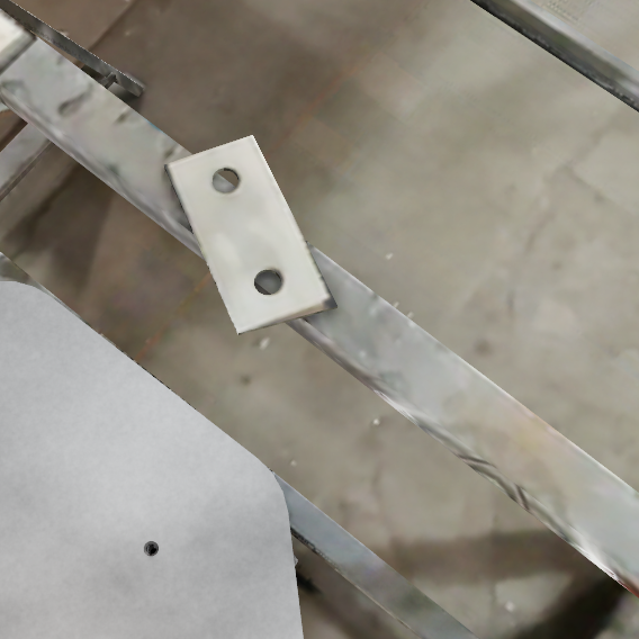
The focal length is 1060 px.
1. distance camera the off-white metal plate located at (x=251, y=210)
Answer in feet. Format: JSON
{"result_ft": 1.7}
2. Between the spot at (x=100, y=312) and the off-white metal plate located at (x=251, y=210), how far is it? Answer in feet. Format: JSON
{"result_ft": 2.9}
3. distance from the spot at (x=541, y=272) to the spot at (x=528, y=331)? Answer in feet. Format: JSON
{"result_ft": 0.3}
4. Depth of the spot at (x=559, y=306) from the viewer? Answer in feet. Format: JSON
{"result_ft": 4.6}
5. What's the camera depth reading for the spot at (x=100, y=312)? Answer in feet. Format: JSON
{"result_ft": 4.5}
